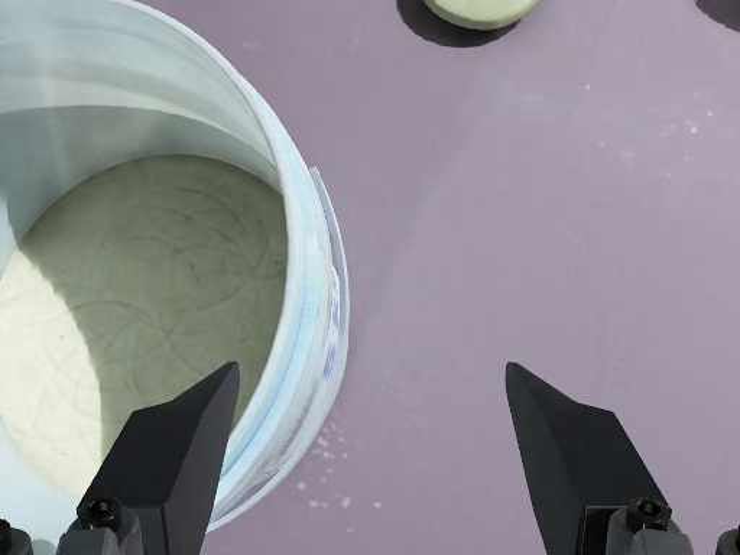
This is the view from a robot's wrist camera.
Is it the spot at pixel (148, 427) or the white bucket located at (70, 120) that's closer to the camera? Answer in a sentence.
The spot at pixel (148, 427) is in front.
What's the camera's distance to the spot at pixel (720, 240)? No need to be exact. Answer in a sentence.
It's roughly 38 cm from the lens.
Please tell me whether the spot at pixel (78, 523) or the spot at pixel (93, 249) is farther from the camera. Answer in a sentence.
My answer is the spot at pixel (93, 249).
